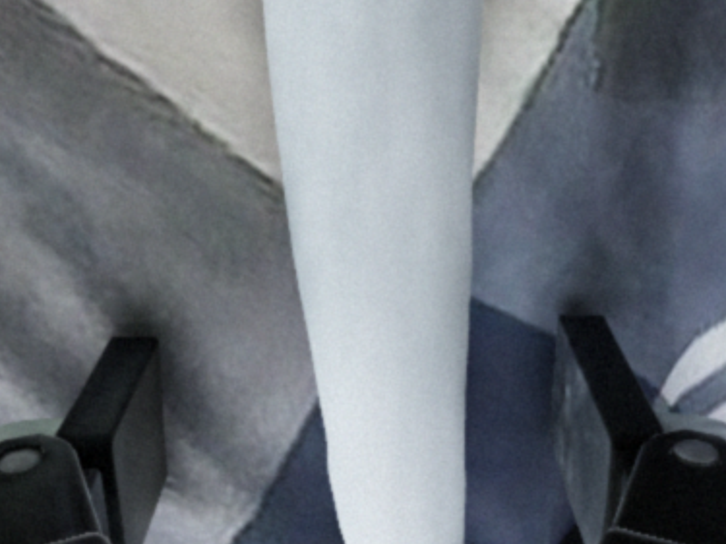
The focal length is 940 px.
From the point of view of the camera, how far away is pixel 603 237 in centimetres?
14.0

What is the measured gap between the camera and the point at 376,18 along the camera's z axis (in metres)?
0.111

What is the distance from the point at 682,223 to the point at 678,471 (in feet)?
0.195

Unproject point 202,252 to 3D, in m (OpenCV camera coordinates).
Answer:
(-0.022, -0.003, 0.131)

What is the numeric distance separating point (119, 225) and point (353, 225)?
35 millimetres

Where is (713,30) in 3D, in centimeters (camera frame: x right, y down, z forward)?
(5.0, -3.5, 13.4)

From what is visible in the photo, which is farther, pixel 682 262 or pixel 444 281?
pixel 682 262

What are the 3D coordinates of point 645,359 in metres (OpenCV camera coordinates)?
(0.048, 0.015, 0.156)

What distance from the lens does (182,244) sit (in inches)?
5.17

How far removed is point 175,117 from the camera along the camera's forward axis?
12.7 cm

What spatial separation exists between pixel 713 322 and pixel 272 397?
0.073m

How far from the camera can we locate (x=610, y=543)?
80mm

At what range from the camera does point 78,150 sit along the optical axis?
0.433 ft

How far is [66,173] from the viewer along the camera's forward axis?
0.436 ft

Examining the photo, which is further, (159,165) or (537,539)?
(537,539)

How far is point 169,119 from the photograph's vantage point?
128 millimetres

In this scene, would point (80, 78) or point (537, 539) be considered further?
point (537, 539)

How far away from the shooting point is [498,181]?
5.01 inches

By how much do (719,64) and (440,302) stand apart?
0.179ft

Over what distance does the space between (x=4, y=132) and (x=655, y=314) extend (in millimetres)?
104
